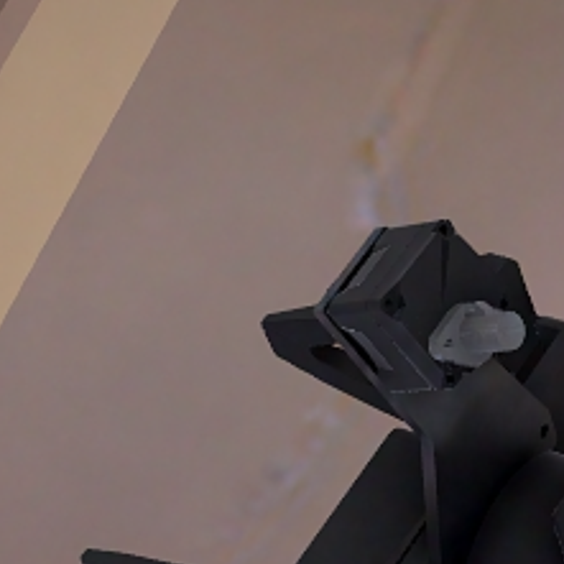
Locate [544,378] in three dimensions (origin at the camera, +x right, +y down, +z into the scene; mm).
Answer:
(60, 22, 484)

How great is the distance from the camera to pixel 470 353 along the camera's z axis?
41.9cm

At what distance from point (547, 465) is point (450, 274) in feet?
0.247

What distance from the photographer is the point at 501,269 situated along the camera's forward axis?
0.511 m

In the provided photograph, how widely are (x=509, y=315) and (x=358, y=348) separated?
0.116 feet

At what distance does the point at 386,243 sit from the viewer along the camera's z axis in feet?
1.413

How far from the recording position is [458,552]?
461mm

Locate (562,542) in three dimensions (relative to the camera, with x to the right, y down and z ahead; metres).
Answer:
(0.060, 0.055, 0.449)

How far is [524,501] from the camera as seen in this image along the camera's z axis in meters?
0.467

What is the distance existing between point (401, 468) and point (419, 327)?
0.071 m

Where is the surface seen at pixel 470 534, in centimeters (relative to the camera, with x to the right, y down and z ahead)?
(4.1, 5.5, 46.3)

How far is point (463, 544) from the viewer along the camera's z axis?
0.462 meters

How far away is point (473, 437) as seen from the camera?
0.454m

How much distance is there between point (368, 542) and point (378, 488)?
14mm

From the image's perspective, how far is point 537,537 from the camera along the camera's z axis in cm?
46.0

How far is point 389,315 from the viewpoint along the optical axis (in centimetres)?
41.4
